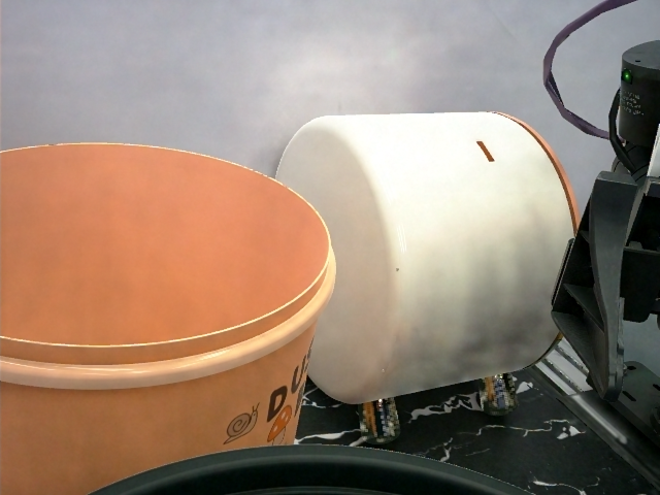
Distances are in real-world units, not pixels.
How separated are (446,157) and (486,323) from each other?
13.1 centimetres

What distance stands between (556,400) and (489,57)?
1.152ft

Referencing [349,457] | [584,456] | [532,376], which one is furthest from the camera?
[532,376]

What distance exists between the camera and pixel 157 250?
1.802ft

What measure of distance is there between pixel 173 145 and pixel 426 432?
32.9cm

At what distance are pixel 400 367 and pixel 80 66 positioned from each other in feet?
1.08

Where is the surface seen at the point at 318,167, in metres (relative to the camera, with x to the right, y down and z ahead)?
(-0.010, -0.066, 0.645)

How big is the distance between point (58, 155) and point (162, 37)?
0.16m

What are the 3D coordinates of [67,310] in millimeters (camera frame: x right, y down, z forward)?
(-185, 45, 552)

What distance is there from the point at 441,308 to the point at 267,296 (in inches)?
5.30

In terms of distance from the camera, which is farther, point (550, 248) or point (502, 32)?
point (502, 32)

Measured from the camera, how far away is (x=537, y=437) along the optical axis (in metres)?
0.69

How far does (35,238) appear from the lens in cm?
51.6

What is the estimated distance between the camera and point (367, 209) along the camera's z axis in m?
0.58

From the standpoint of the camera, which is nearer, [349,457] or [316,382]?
[349,457]

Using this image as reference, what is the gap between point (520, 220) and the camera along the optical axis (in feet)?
1.98

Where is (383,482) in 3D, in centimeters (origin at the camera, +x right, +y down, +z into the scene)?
(1.7, 7.5, 25.1)

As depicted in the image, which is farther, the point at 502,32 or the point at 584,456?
the point at 502,32

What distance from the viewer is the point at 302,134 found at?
2.183 feet

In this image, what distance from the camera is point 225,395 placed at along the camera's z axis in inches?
14.09

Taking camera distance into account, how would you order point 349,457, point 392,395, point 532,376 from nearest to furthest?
1. point 349,457
2. point 392,395
3. point 532,376

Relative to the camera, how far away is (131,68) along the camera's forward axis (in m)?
0.61

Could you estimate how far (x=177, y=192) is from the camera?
530 mm
